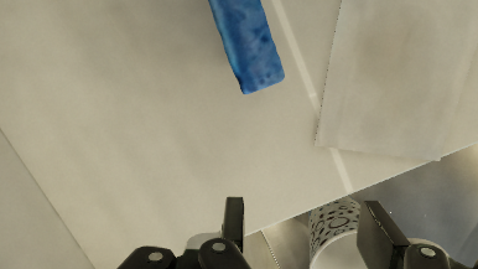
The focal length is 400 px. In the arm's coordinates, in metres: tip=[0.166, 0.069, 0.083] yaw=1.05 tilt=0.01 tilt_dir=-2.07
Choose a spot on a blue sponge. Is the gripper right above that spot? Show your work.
Blue sponge: pixel (252, 31)
Going straight down, the gripper lands at: (280, 149)
Error right in the picture: about -0.023 m
Error up in the picture: about 0.074 m
Picture right, in the arm's axes = (cos(yaw), sin(yaw)) = (cos(1.05), sin(1.05)) = (0.498, 0.867)
Picture up, in the arm's axes = (-sin(yaw), cos(yaw)) = (-0.867, 0.498)
Move = error right * picture right + error up * picture up = -0.023 * (0.498, 0.867) + 0.074 * (-0.867, 0.498) = (-0.076, 0.017) m
New position = tip + move = (0.166, 0.069) + (-0.076, 0.017) = (0.090, 0.086) m
Length of the move = sqrt((-0.076)^2 + 0.017^2) = 0.078 m
Lined up (within 0.02 m)? 0.078 >= 0.02, so no
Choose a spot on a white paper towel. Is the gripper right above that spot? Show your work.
White paper towel: pixel (386, 21)
Going straight down, the gripper lands at: (280, 149)
Error right in the picture: about 0.056 m
Error up in the picture: about 0.078 m
Picture right, in the arm's axes = (cos(yaw), sin(yaw)) = (cos(1.05), sin(1.05)) = (0.498, 0.867)
Picture up, in the arm's axes = (-sin(yaw), cos(yaw)) = (-0.867, 0.498)
Move = error right * picture right + error up * picture up = 0.056 * (0.498, 0.867) + 0.078 * (-0.867, 0.498) = (-0.040, 0.087) m
New position = tip + move = (0.166, 0.069) + (-0.040, 0.087) = (0.126, 0.156) m
Length of the move = sqrt((-0.040)^2 + 0.087^2) = 0.096 m
Lined up (within 0.02 m)? 0.096 >= 0.02, so no
